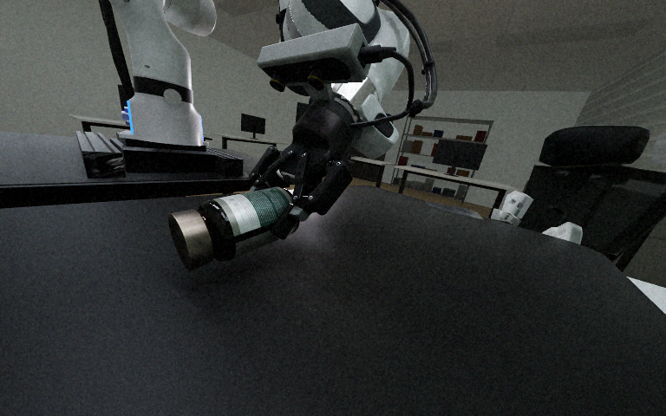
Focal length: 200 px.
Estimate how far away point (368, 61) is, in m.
0.170
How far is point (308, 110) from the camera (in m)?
0.248
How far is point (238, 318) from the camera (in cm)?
16.9
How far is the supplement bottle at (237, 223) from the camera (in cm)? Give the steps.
Physical span ≈ 7.6 cm
Edge pixels: (209, 233), (285, 208)
Apparent span = √((285 - 209)² + (233 - 208)²) = 80 px
Depth = focal length · physical span / apparent span = 200 · 7.6 / 80 = 19.0 cm
